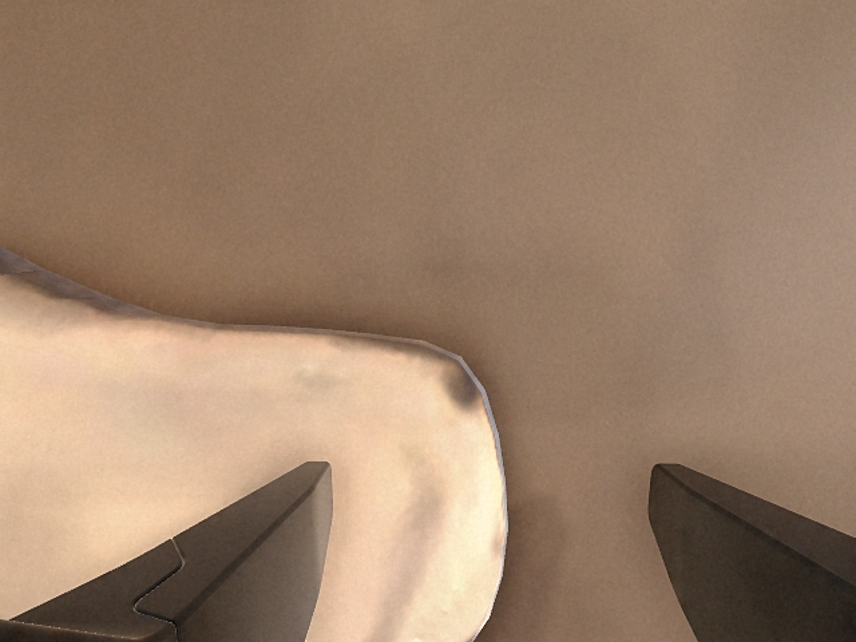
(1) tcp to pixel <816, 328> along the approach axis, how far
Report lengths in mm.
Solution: That'd be 29 mm.
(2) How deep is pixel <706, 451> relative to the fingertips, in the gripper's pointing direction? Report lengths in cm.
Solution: It's 2 cm.
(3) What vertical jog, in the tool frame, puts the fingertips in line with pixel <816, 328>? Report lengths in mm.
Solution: Shift 22 mm up.
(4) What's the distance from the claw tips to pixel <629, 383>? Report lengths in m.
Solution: The gap is 0.04 m.
